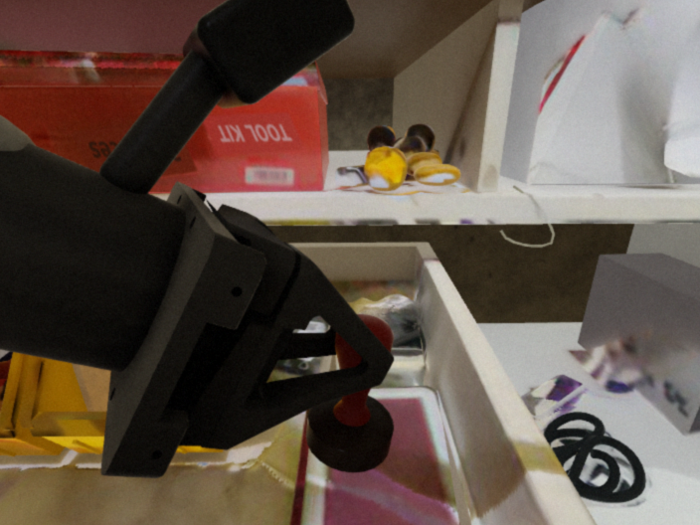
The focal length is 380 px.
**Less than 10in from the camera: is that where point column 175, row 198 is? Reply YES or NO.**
YES

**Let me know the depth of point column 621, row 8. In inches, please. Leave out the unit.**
8.7

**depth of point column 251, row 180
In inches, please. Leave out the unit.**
10.4

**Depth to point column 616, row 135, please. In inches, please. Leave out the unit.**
10.4

